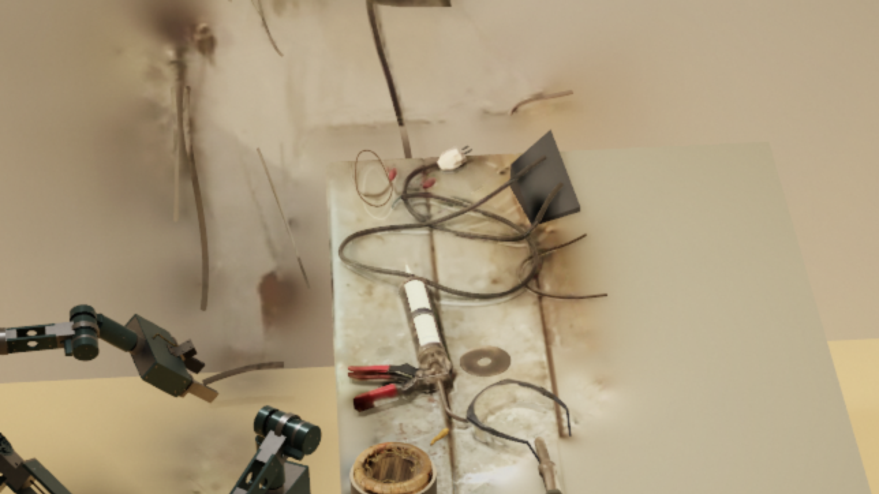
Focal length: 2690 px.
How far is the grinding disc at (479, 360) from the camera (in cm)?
473.4
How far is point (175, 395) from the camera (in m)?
4.784
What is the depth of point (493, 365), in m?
4.773
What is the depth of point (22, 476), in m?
3.765
